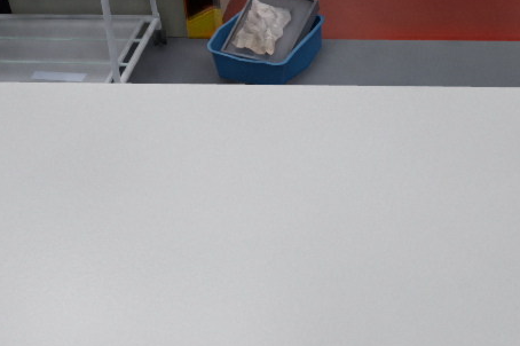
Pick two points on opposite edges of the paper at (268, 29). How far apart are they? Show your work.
True span ≈ 10.7 cm
Opposite edges: (246, 19), (281, 36)
Span in the image = √((281 − 246)² + (36 − 19)²) = 39 px
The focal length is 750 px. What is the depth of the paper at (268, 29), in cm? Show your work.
Distance from the camera = focal length × true span / span in the image = 750 × 10.7 / 39 = 205.8 cm
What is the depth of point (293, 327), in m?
0.338
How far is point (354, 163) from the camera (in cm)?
41.7
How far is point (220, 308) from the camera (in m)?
0.351
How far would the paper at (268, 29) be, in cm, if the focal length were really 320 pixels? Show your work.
Distance from the camera = focal length × true span / span in the image = 320 × 10.7 / 39 = 87.8 cm
